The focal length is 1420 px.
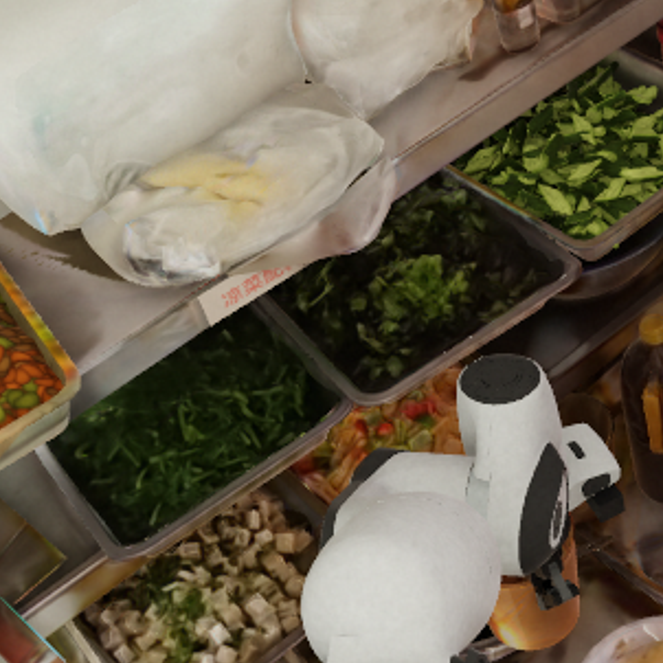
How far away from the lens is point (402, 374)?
1.459m

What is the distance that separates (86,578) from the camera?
142.7 cm

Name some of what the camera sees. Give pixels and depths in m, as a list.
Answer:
- white plastic bag (178, 3): 1.319 m

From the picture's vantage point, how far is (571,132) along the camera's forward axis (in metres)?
1.646

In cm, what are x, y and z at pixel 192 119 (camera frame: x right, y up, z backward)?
(-13.6, 20.7, -138.2)

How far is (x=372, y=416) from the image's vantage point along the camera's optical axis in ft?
5.507

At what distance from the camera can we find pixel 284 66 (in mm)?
1434

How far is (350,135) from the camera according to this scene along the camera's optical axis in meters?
1.365

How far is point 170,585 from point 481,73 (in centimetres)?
64.1

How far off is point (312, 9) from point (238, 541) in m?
0.595

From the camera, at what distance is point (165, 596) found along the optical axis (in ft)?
5.130

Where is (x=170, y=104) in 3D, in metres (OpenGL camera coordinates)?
(-0.155, 0.218, -1.359)

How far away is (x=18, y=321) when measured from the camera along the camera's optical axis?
1.313 m
